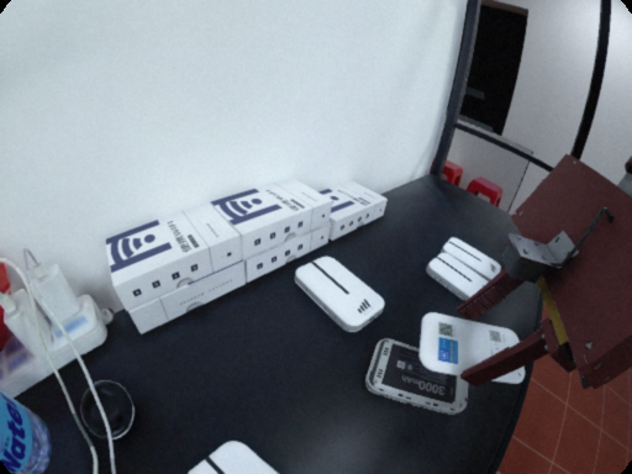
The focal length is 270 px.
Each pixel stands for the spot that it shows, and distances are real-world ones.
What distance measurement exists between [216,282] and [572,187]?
345mm

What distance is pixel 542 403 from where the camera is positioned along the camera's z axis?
33.58 inches

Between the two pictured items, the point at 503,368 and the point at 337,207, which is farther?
the point at 337,207

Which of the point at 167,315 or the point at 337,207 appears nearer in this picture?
the point at 167,315

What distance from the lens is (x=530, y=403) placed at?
869 millimetres

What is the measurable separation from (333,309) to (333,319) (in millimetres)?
12

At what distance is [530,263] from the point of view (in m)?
0.125

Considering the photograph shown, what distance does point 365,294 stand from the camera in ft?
0.983

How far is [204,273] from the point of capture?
26.0 cm

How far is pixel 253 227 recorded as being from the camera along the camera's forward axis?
284mm

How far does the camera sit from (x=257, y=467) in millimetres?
139

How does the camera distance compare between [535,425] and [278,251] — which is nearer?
[278,251]

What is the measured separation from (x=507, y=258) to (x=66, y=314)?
392 mm

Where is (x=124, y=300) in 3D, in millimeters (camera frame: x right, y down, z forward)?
(-180, 60, 200)

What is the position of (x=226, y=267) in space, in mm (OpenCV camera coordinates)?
(-98, 33, 281)

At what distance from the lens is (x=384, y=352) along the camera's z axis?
0.783 feet

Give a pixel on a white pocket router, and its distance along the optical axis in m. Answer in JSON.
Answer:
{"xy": [319, 274], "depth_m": 0.318}

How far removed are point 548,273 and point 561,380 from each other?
1.761 meters
